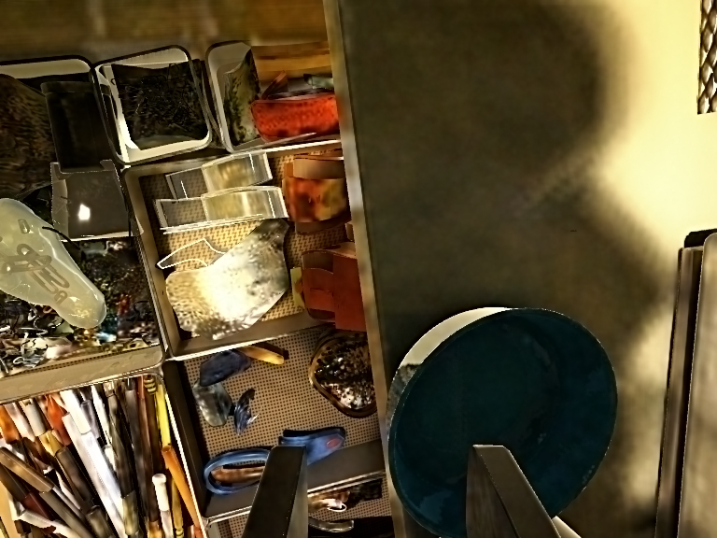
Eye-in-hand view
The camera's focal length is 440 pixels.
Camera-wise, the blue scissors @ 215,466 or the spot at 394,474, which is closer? spot at 394,474
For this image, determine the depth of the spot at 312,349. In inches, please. 17
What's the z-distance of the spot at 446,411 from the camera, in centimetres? 23
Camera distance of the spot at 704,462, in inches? 10
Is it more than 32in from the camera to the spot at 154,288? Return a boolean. False
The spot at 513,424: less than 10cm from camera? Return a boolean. False
